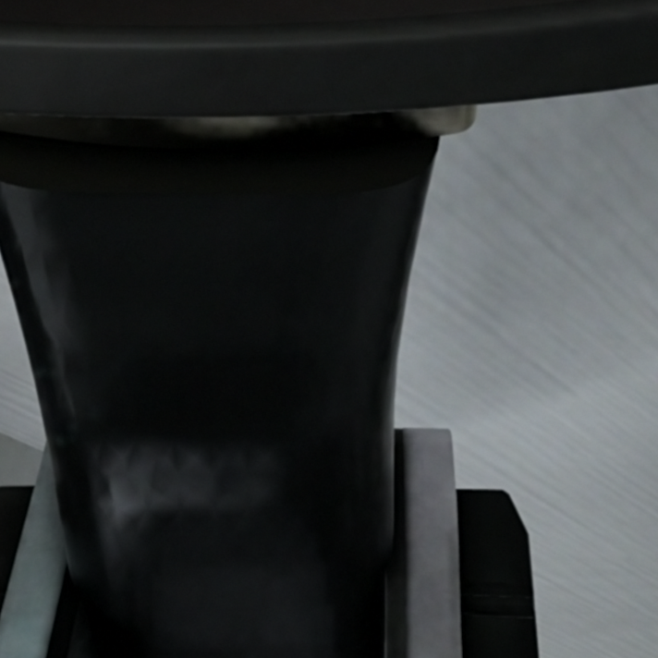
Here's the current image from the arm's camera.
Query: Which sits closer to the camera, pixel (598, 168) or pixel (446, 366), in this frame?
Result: Pixel (598, 168) is nearer the lens.
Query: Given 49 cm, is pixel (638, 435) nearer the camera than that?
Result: Yes
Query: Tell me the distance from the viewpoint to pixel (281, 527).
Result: Depth: 10 cm.
